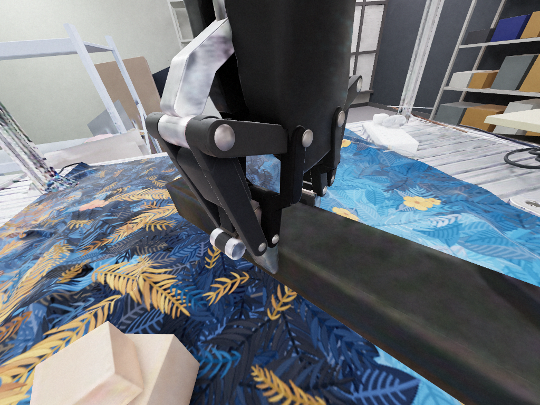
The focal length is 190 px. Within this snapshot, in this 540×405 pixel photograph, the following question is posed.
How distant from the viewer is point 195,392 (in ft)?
0.478

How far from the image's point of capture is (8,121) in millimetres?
382

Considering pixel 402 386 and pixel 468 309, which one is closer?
pixel 468 309

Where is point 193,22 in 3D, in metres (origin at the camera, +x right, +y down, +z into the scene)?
(-0.029, -0.068, 0.073)

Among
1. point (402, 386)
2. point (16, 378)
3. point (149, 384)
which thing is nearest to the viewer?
point (149, 384)

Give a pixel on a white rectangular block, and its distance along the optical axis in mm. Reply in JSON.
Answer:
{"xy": [384, 127], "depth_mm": 542}

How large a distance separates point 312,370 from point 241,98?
0.194m

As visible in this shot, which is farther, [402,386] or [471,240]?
[471,240]

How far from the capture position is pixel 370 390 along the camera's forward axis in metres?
0.139

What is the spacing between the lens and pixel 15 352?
0.585ft

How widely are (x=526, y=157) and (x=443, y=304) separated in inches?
22.28

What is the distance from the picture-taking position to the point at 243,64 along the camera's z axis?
65mm

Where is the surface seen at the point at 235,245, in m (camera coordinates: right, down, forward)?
(-0.016, 0.020, 0.091)

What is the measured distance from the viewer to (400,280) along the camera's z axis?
0.095m

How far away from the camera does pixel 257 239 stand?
0.093 m

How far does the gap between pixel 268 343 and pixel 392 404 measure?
0.093 metres

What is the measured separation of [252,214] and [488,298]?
109mm

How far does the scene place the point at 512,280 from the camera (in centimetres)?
9.0
